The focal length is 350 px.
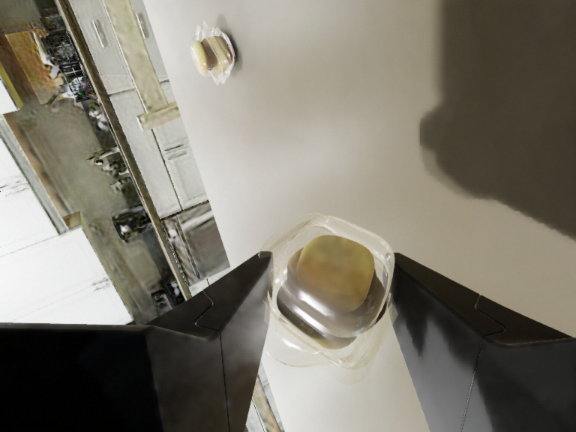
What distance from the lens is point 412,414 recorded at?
0.835ft

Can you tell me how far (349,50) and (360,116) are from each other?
0.101 ft

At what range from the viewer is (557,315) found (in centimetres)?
12.6

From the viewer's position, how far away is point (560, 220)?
11.2 cm

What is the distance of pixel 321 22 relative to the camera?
173 mm

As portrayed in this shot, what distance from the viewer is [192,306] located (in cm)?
7.0

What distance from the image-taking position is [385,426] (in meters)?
0.308

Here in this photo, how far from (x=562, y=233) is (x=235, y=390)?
0.111 m

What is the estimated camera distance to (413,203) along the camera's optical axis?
16.7cm

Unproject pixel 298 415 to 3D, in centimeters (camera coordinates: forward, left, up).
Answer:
(65.0, -2.0, -36.8)

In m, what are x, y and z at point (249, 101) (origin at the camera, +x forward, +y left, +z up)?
(0.285, 0.031, 0.093)

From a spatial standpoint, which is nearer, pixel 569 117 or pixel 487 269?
pixel 569 117

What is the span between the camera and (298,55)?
201 mm

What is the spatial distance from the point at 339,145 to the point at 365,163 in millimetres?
22

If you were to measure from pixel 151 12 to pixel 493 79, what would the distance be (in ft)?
1.481

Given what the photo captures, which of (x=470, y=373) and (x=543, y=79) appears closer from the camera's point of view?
(x=470, y=373)

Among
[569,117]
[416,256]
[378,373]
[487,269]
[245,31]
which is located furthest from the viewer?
[378,373]

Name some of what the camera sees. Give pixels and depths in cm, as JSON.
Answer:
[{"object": "wooden chair", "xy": [148, 91], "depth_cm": 65.6}]
